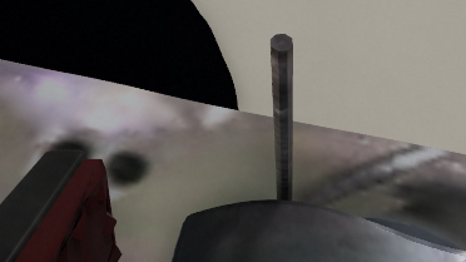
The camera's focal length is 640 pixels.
With a tolerance of 1.5cm, is the gripper pointed at point (164,201)? (Y/N)
N
From fingertips to point (424,114), what's the distance? Answer in cm.
I'd put it at 31.3cm.
Tell me if the tool tip is pointed at point (85,133) with no more than 3.7cm of miss. (Y/N)
N
